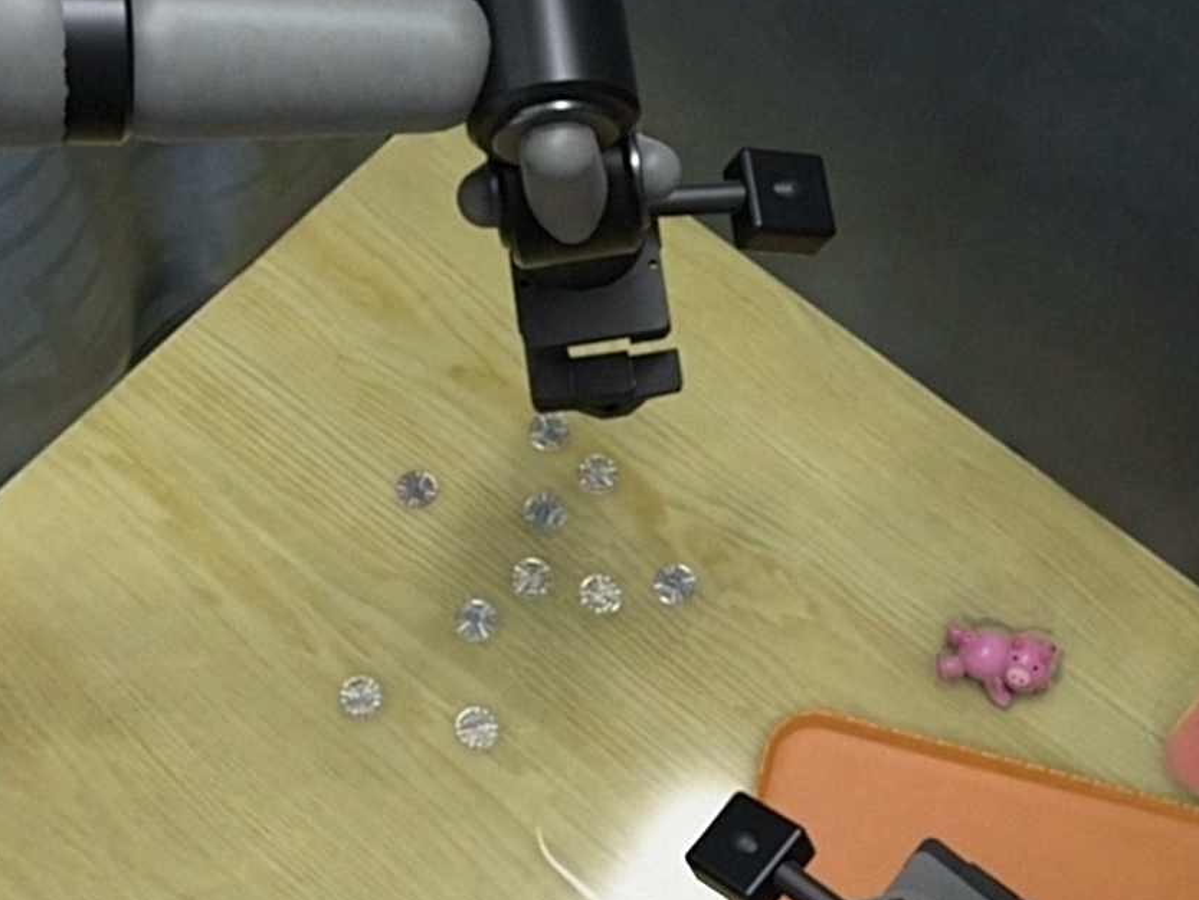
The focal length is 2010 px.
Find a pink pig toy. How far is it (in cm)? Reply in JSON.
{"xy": [983, 657], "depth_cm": 114.9}
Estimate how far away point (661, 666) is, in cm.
116.4
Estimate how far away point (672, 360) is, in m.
0.889
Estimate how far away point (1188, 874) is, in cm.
112.0
